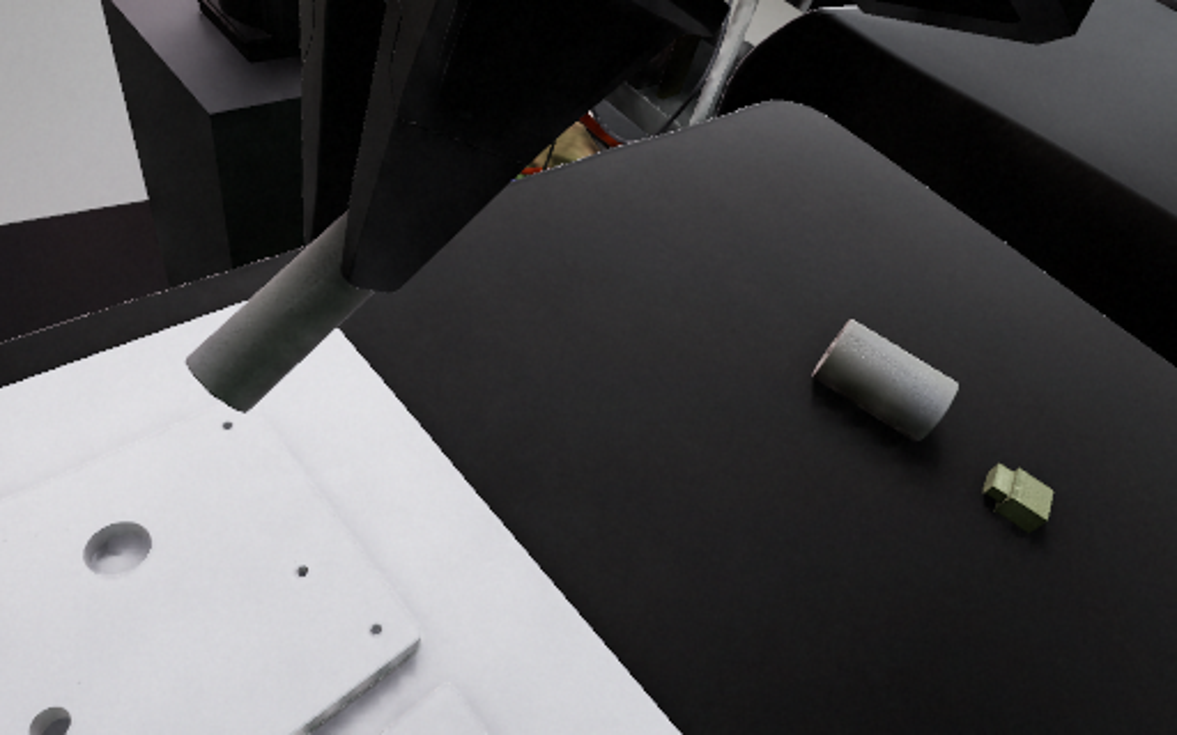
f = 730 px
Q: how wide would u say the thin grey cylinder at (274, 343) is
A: 0.015 m
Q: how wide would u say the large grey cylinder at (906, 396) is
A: 0.034 m
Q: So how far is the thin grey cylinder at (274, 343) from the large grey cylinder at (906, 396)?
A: 0.288 m
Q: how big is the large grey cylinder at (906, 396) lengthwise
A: 0.059 m
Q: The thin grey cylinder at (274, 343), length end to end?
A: 0.032 m
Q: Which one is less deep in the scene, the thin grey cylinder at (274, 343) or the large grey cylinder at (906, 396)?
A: the thin grey cylinder
